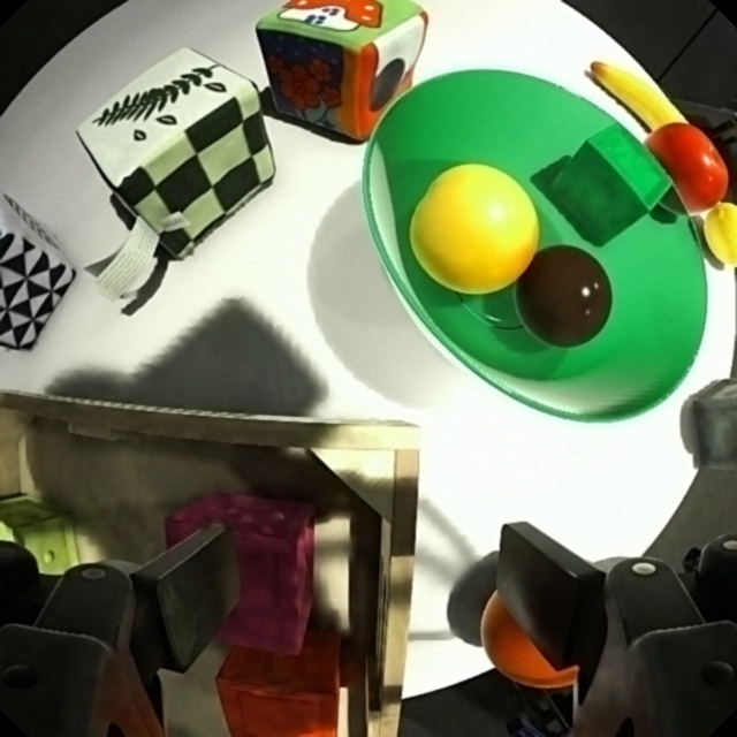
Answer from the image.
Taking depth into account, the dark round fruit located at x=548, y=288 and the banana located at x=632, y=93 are 299 millimeters apart.
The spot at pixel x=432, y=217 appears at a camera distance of 130 millimeters.
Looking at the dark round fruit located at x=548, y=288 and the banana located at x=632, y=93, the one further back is the banana.
